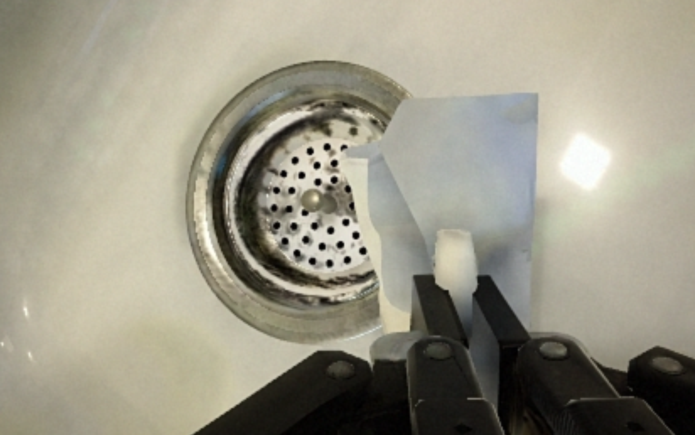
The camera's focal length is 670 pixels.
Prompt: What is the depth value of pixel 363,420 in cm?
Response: Approximately 11.4 centimetres

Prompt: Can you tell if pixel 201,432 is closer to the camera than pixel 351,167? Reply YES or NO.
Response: YES

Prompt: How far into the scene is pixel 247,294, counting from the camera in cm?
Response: Approximately 27.1 centimetres

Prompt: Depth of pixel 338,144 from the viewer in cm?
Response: Approximately 28.7 centimetres

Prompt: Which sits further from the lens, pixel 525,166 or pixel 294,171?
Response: Pixel 294,171

